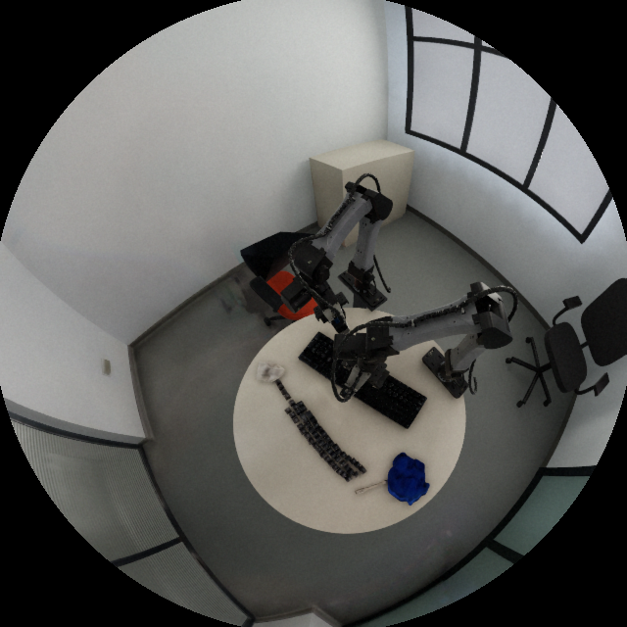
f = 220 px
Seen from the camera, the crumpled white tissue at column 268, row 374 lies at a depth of 72 centimeters.
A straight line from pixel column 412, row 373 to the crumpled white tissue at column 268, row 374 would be 49 centimeters long.
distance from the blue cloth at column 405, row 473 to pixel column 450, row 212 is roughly 224 centimeters
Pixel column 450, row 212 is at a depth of 176 centimeters.
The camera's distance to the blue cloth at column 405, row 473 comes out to 49 centimeters.
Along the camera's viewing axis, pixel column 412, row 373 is 68 centimeters out.
